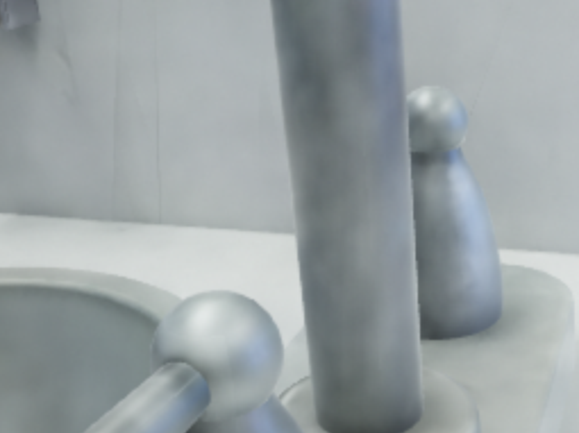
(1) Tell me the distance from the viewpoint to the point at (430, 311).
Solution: About 19.2 cm
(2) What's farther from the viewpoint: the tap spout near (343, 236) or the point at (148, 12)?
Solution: The point at (148, 12)
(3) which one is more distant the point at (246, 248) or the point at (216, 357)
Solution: The point at (246, 248)
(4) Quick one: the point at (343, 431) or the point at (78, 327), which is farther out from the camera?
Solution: The point at (78, 327)
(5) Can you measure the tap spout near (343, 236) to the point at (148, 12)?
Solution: About 17.4 cm
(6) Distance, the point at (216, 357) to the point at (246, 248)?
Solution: About 19.5 cm
